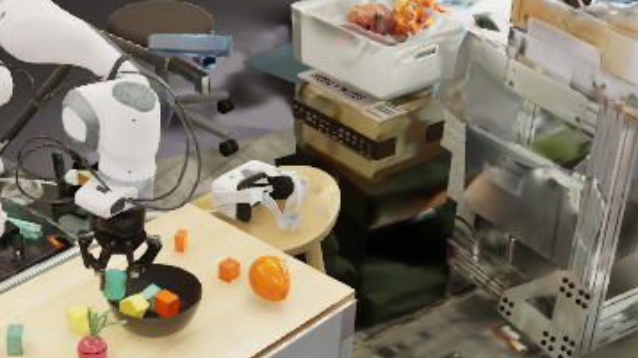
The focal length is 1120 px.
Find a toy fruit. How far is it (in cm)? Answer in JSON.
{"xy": [266, 268], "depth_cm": 202.0}
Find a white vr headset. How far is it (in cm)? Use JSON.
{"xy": [271, 187], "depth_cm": 255.6}
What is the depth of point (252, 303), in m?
2.049
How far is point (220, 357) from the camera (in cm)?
191.6
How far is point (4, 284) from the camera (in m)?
2.135
